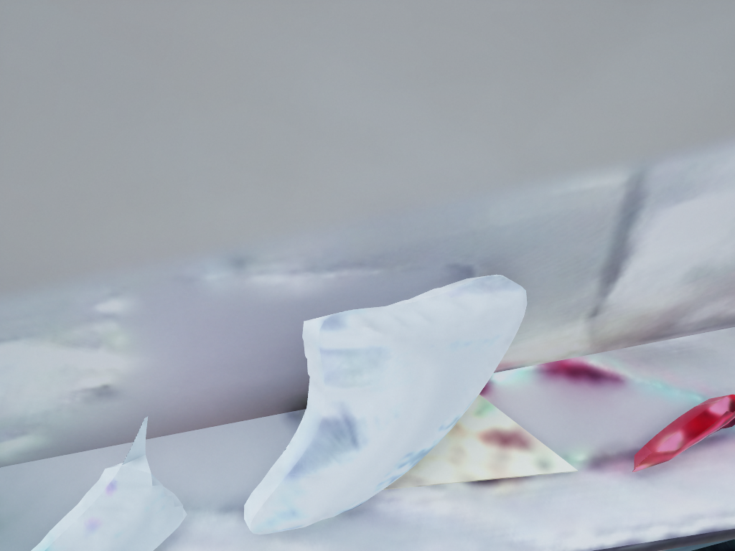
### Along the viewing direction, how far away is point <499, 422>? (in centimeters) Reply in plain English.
It's roughly 44.6 centimetres from the lens.

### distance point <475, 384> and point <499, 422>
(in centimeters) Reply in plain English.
Around 8.5 centimetres.

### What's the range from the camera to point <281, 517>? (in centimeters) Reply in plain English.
Point <281, 517> sits about 37.4 centimetres away.

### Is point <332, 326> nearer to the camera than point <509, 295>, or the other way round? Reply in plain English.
Pretty sure it's point <332, 326>.

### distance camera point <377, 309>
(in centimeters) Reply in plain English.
Looks like 32.9 centimetres.

